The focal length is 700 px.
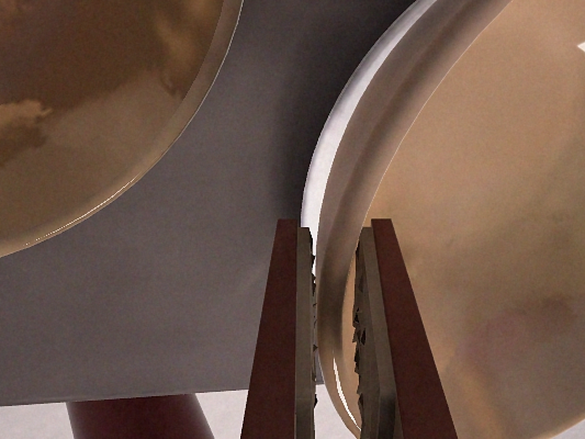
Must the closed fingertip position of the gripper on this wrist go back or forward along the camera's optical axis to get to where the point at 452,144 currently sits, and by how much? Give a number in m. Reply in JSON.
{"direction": "forward", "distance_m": 0.037}

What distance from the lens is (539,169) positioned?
0.602 feet

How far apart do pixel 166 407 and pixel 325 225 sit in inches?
23.60

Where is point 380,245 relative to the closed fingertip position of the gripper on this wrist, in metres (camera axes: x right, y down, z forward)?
(0.007, -0.006, -0.013)

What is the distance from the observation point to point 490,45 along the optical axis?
15.4cm

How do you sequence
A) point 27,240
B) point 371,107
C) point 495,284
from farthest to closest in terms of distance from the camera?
point 495,284
point 27,240
point 371,107

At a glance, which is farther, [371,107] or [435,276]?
[435,276]

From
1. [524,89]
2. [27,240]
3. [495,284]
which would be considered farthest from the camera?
[495,284]

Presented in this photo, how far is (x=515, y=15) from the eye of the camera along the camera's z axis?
150mm

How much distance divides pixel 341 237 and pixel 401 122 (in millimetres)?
20

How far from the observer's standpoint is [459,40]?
0.321 ft

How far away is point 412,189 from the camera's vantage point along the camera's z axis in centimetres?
16.5

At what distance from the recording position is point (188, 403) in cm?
70.0

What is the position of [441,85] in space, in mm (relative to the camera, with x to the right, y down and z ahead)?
(33, -30, 153)

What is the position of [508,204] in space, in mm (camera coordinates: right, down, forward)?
(58, -4, 185)

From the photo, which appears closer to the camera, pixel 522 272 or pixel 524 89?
pixel 524 89

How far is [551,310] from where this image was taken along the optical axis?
190mm

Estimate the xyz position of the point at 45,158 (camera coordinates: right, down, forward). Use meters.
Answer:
(-0.053, -0.013, 0.150)

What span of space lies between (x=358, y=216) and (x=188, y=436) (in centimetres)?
59.3

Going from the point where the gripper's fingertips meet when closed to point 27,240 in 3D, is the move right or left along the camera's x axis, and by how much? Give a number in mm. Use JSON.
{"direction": "left", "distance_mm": 61}

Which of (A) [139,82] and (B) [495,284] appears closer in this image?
(A) [139,82]

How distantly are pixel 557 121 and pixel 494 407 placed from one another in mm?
74

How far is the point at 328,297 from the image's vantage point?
0.113 metres

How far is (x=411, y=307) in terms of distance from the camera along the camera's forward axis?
10.1 centimetres

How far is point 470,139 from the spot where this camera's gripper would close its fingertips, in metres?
0.060

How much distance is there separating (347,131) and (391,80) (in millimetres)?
16

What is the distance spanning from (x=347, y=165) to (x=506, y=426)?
9.7cm
